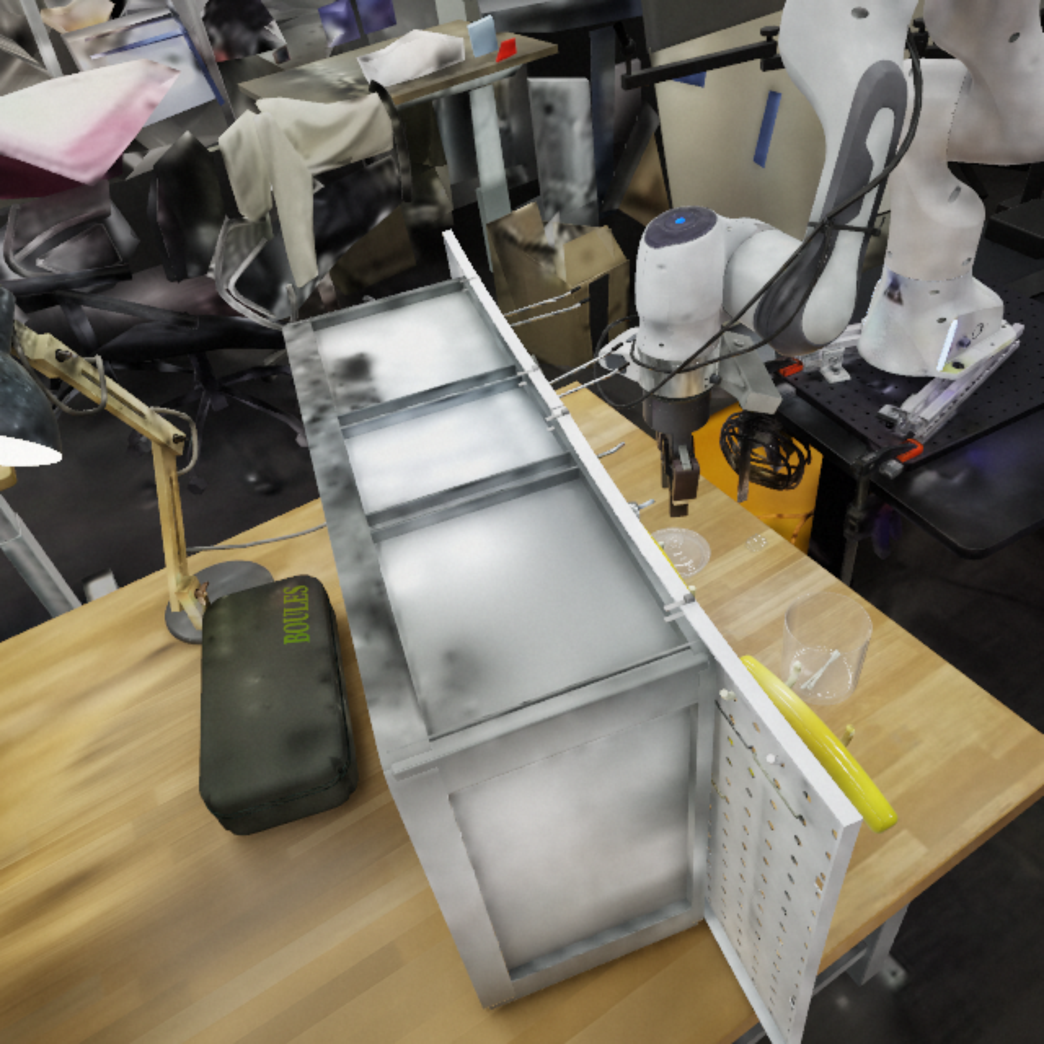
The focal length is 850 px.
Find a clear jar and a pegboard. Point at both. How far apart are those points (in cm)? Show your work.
Clear jar: at (822, 671), depth ≈ 88.7 cm
Pegboard: at (460, 444), depth ≈ 72.6 cm
Difference in the image plane ≈ 43.0 cm
Depth difference = 88.7 − 72.6 = 16.1 cm
Straight-line distance = √(difference in the image plane² + depth difference²) = √(43.0² + 16.1²) = 45.9 cm
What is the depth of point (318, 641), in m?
0.99
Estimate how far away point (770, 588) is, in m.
1.07
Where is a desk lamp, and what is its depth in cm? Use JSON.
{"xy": [25, 424], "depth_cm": 75.9}
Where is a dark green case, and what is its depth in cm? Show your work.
Location: (248, 640)
Edge pixels: (200, 715), (347, 694)
Apparent span = √((347 − 200)² + (715 − 694)²) = 148 px
Actual span ≈ 16.0 cm
Depth = focal length × actual span ÷ apparent span = 850 × 16.0 ÷ 148 = 91.9 cm
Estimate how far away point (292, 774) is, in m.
0.87
